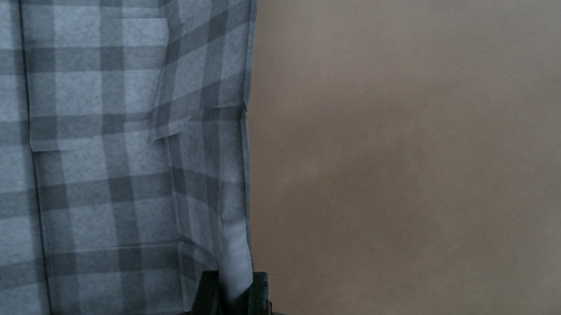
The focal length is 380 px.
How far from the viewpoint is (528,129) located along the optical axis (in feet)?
1.456

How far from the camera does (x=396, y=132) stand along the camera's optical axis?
353mm

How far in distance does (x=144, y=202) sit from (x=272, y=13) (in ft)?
0.552

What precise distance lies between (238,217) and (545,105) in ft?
1.432

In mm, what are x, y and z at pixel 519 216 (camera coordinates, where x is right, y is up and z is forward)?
(251, -62, 443)

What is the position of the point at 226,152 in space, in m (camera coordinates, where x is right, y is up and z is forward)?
(-0.024, 0.002, 0.166)

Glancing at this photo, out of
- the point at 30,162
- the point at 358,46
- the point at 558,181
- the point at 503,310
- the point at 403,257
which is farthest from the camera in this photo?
the point at 558,181

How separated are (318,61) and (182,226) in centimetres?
17.2

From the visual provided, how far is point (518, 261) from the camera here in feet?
1.458

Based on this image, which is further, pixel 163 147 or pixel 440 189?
pixel 440 189

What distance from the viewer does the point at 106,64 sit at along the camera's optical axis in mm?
216

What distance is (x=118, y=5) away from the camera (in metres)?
0.222

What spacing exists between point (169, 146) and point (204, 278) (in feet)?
0.296

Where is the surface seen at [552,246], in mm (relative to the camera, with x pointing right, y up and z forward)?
(302, -99, 473)

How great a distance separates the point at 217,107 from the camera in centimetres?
17.6

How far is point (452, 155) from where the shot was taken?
0.389 m

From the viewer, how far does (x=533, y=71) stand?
0.443 meters

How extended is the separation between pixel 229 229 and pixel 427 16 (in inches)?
12.12

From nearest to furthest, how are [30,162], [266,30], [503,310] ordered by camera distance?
[30,162] < [266,30] < [503,310]

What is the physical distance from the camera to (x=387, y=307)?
35.8 centimetres

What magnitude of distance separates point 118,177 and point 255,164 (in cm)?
10.3

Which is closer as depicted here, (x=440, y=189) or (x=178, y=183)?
(x=178, y=183)

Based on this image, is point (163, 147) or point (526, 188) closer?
point (163, 147)
